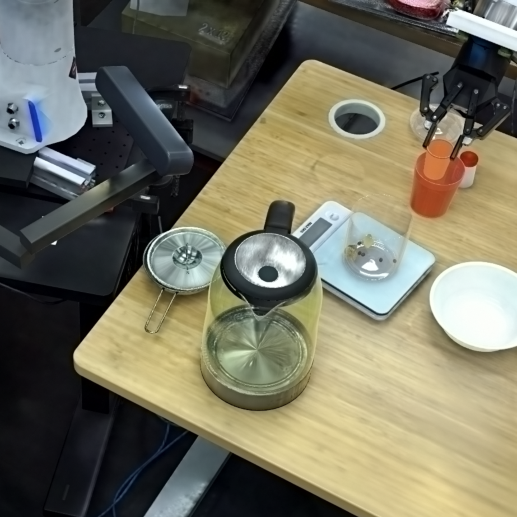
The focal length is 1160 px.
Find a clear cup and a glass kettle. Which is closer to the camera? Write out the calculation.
Clear cup: pixel (388, 251), depth ≈ 163.5 cm
Glass kettle: pixel (246, 338), depth ≈ 147.6 cm
Comparison: 147.6 < 163.5
Answer: glass kettle
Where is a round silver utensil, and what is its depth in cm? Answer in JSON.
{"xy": [189, 292], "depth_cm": 169.7}
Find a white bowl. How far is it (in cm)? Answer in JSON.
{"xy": [478, 317], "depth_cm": 169.2}
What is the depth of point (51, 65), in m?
1.70
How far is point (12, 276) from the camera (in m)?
1.72
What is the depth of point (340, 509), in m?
2.35
